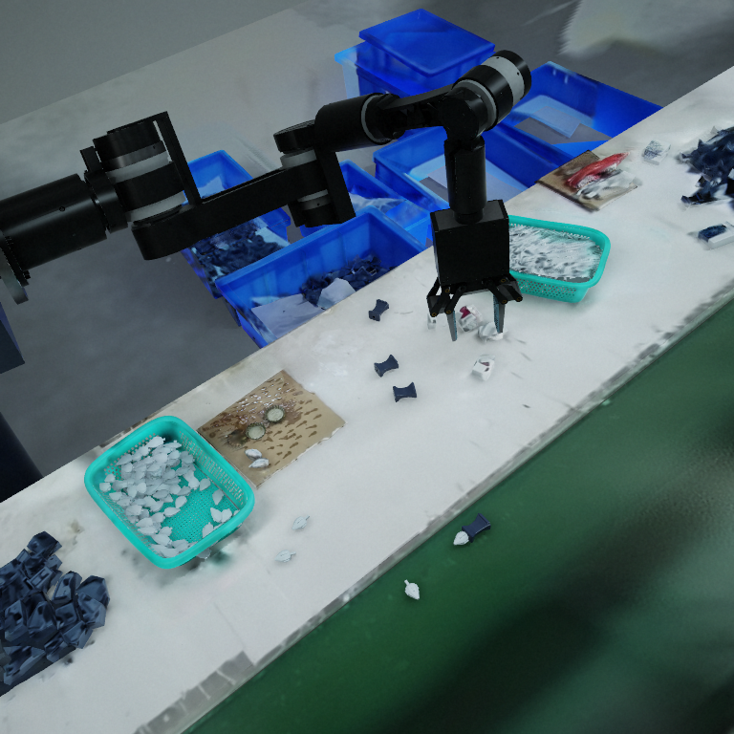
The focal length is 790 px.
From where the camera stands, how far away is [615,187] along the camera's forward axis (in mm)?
1490

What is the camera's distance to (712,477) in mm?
1071

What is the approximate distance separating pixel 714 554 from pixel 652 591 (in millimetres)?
100

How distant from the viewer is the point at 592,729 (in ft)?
2.841

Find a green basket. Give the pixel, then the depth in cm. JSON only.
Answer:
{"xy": [174, 425], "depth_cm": 113.0}

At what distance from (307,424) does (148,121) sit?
475 millimetres

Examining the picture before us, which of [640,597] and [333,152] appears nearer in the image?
[640,597]

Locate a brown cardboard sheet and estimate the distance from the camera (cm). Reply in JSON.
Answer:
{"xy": [311, 420], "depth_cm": 117.6}

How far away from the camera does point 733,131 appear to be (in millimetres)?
1573

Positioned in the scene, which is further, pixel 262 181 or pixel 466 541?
pixel 262 181

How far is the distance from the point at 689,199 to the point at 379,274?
0.630m

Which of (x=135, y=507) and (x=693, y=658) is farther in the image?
(x=135, y=507)

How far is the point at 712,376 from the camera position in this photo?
1190 mm

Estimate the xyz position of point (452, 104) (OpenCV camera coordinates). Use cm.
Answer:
(9.3, -28.6, 85.6)

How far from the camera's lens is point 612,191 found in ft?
4.869

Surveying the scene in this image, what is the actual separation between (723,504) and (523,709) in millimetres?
394

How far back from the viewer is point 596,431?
1136 millimetres

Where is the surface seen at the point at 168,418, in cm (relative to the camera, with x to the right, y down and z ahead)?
(-28.5, 7.3, 112.8)

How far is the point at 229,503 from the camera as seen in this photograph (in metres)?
1.089
